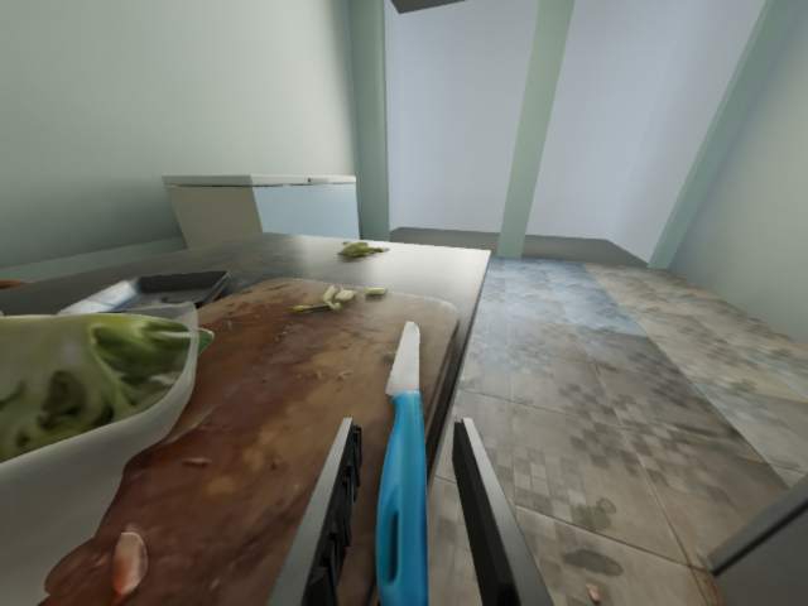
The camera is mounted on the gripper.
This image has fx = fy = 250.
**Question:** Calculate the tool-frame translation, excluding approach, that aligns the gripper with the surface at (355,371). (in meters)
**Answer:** 0.038 m left, 0.023 m down.

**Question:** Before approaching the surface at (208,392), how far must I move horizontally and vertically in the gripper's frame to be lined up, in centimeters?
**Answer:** 13.6 cm left, 2.7 cm down.

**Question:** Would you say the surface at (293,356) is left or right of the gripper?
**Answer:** Left.

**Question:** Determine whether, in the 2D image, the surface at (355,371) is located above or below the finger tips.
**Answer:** Above.

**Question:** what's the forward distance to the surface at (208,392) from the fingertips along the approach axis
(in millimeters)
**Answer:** 70 mm.

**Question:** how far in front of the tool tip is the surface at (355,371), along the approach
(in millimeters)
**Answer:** 90 mm.

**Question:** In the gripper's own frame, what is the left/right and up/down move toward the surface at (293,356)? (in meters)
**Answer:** 0.093 m left, 0.020 m down.

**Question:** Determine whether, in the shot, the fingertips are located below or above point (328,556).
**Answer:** Above.

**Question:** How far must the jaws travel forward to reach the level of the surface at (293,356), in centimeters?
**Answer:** 10.8 cm.

